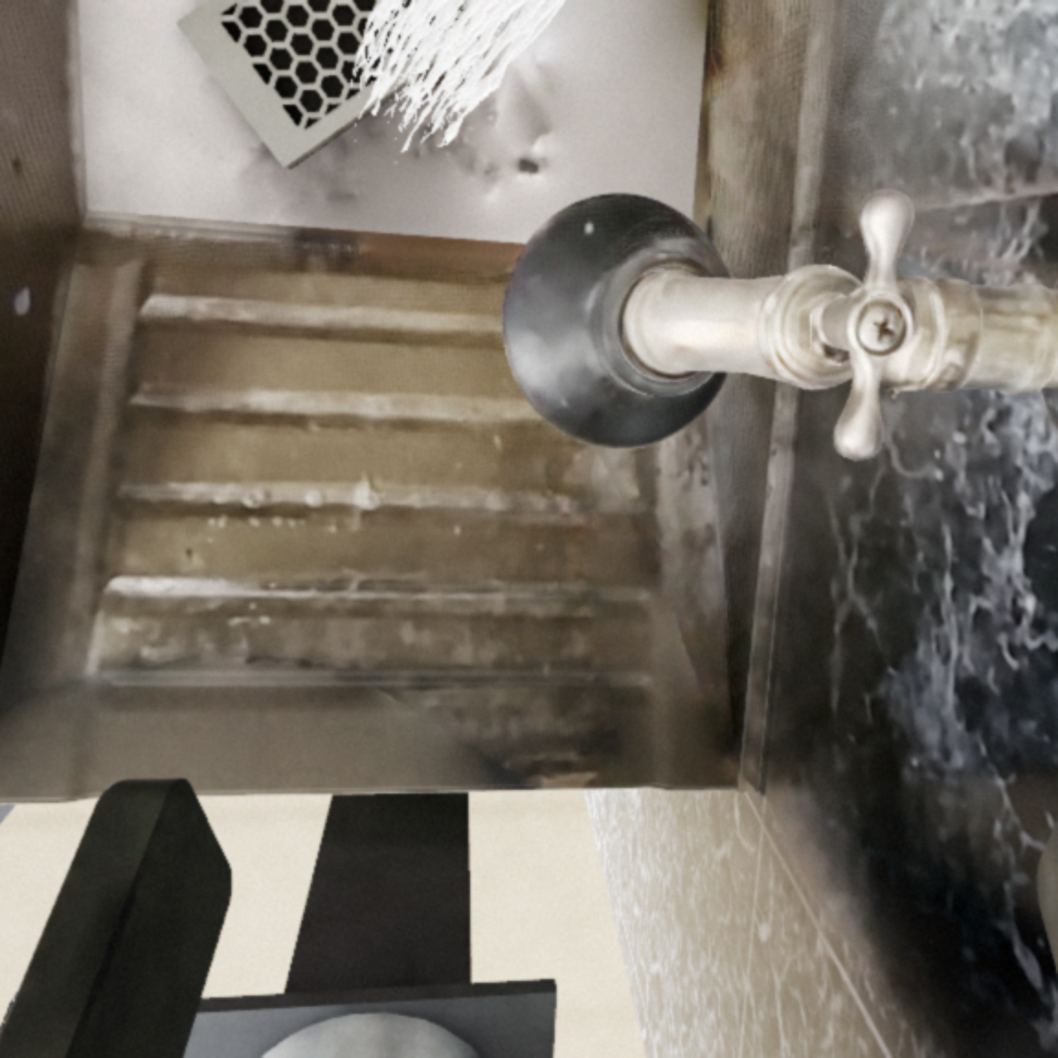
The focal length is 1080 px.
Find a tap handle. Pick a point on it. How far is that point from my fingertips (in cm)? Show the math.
Where the fingertips would meet: at (637, 726), depth ≈ 12.1 cm
Tap handle: at (860, 316), depth ≈ 22.9 cm
Ahead = object depth - fingertip depth = 22.9 - 12.1 = 10.8 cm
Right of the fingertips ≈ 4.4 cm
Down from the fingertips ≈ -6.7 cm
Straight-line distance = √(ahead² + right² + down²) = √(10.8² + 4.4² + (-6.7)²) = 13.4 cm
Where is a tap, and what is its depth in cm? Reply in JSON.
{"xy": [608, 353], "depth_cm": 29.1}
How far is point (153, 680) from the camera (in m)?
0.59
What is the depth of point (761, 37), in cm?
59.8
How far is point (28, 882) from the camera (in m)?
1.44
